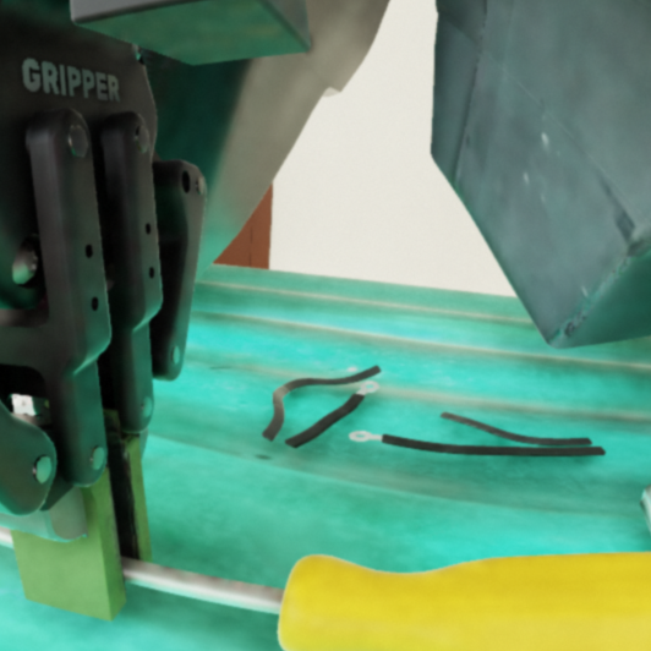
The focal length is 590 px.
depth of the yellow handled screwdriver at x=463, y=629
10.4 centimetres

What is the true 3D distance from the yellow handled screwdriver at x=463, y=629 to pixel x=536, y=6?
28.5 centimetres

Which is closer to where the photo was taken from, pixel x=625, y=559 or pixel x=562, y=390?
Pixel x=625, y=559

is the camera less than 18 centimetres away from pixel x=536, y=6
Nope

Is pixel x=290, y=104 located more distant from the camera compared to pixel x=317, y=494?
Yep

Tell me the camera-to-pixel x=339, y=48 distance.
48.6 centimetres

